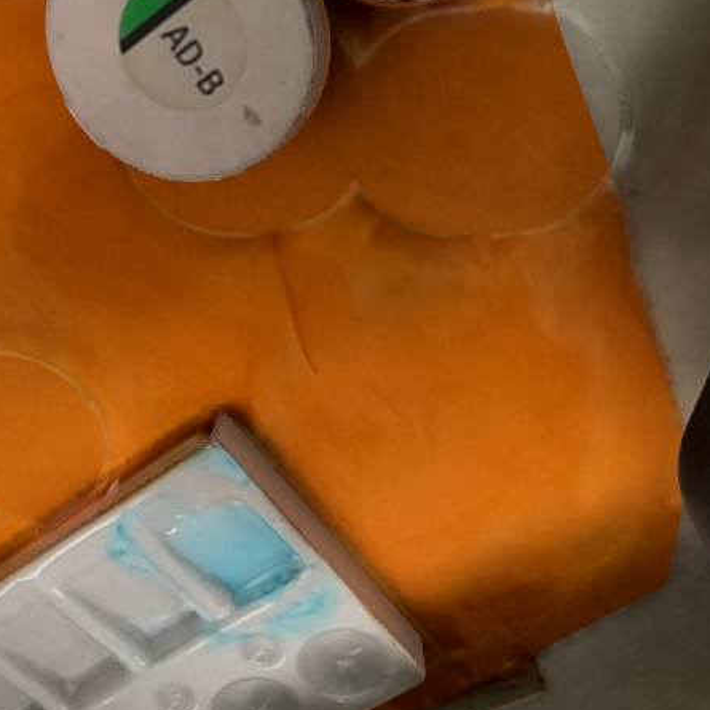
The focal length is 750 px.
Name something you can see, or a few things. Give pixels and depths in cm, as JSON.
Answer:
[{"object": "white palette", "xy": [243, 659], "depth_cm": 28.1}]

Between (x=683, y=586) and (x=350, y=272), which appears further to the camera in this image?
(x=683, y=586)

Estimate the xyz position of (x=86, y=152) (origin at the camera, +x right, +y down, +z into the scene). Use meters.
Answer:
(-0.079, -0.060, 0.225)

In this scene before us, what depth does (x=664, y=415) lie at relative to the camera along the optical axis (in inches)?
10.38

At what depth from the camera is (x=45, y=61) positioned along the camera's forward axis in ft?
0.705

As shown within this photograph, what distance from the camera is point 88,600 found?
0.272 meters

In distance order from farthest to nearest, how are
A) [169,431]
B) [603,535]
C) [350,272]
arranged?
1. [603,535]
2. [169,431]
3. [350,272]

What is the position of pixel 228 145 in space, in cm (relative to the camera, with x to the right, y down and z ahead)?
(-2.9, -4.8, 17.3)

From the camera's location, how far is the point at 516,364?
254 mm

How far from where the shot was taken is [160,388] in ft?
0.843

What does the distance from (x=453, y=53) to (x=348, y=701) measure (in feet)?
0.770

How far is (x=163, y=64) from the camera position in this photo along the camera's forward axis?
6.53 inches

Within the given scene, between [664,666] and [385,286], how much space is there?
0.211 meters

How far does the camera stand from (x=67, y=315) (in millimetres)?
246

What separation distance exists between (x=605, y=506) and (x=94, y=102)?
0.218 metres

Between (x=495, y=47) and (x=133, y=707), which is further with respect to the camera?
(x=133, y=707)

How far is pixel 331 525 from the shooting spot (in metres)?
0.281
